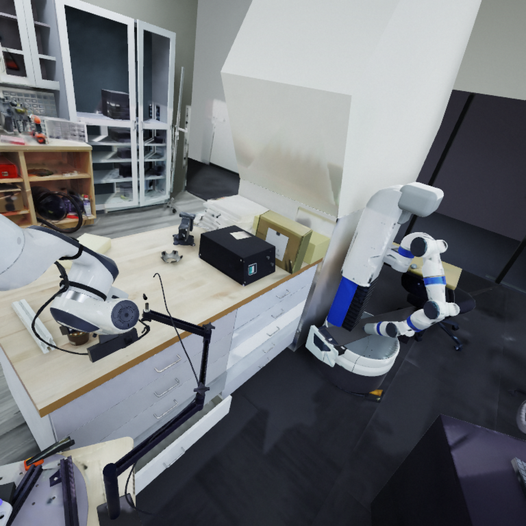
[request] I'd like the real length of the black box seen at column 244, row 260, please. Give it in centimetres. Roughly is fine. Leave out the unit.
[reply] 43
[request] Which is nearest the camera out of the black box seen at column 244, row 260 and the drawer seen at column 129, row 383?
[reply] drawer
